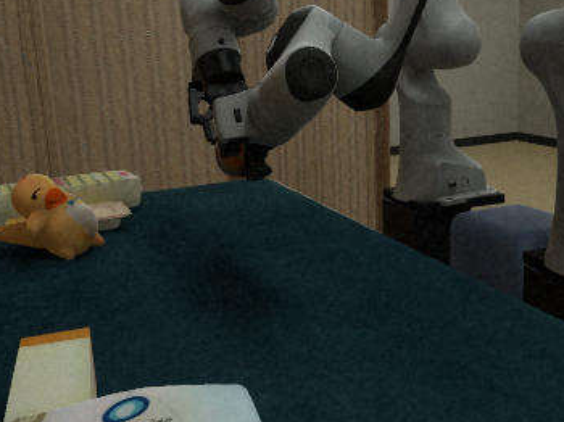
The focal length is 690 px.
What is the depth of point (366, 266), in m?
1.12
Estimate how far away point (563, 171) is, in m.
1.00
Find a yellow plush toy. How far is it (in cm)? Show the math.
Position in the image: (44, 200)
Opposite edges: (37, 247), (53, 182)
Size in pixels = √((53 - 37)² + (247 - 182)²) = 67 px
Physical size ≈ 12.7 cm
Distance = focal length × physical size / size in pixels = 690 × 12.7 / 67 = 130.8 cm
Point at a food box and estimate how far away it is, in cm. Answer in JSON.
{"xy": [121, 208], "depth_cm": 144.3}
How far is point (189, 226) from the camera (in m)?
1.40
